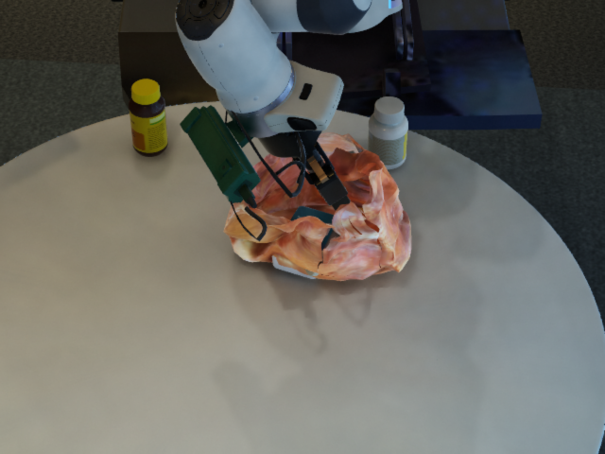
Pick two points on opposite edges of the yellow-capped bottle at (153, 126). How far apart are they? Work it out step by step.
Physical size ≈ 4.8 cm
Opposite edges: (131, 128), (166, 125)
Size in pixels = √((166 - 131)² + (128 - 125)²) = 35 px
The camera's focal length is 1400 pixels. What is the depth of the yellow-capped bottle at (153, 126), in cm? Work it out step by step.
Depth = focal length · physical size / size in pixels = 1400 · 4.8 / 35 = 192.0 cm
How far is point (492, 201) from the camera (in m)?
1.896
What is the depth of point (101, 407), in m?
1.641
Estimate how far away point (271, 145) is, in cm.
157.4
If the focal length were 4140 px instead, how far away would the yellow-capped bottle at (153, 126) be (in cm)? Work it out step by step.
Depth = focal length · physical size / size in pixels = 4140 · 4.8 / 35 = 567.8 cm
